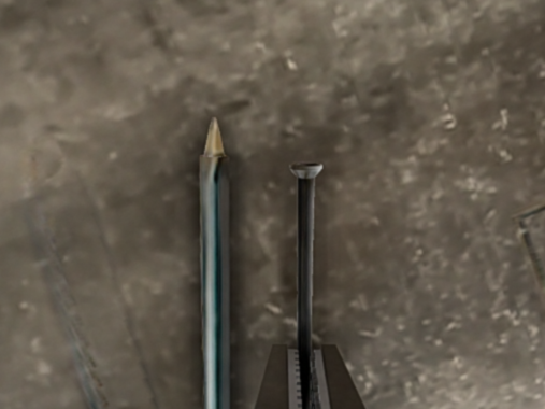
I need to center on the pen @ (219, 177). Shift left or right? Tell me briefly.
Confirmed: left.

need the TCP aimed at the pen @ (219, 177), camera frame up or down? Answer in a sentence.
Go up to aim at the pen @ (219, 177).

